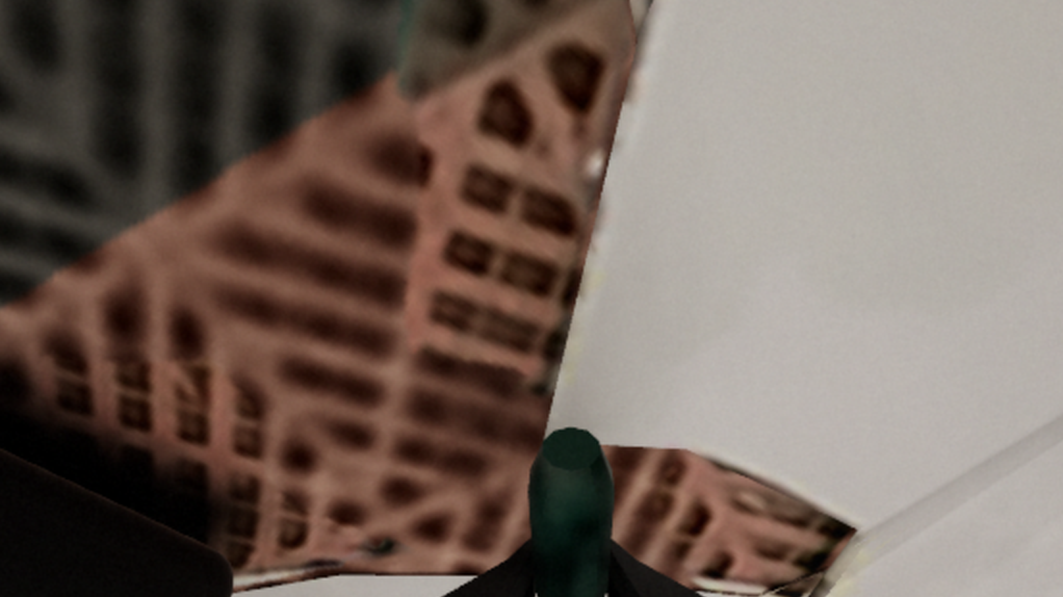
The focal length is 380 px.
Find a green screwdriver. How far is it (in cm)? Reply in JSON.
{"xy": [567, 478], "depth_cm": 11.9}
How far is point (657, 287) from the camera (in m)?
0.173
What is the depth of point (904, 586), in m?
0.228
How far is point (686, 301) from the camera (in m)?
0.173
